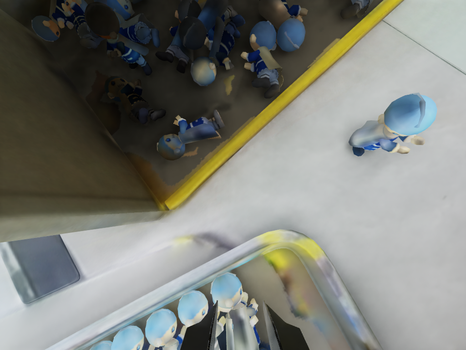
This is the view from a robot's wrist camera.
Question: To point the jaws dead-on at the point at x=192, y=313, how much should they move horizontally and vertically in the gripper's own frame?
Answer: Move 3.5cm to the left and 2.1cm down.

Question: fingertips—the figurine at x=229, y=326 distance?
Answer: Around 3.6cm to the figurine at x=229, y=326.

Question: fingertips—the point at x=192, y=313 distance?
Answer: Around 4.7cm to the point at x=192, y=313.

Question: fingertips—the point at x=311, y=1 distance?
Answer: Around 26.5cm to the point at x=311, y=1.

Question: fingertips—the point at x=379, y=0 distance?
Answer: Around 27.4cm to the point at x=379, y=0.

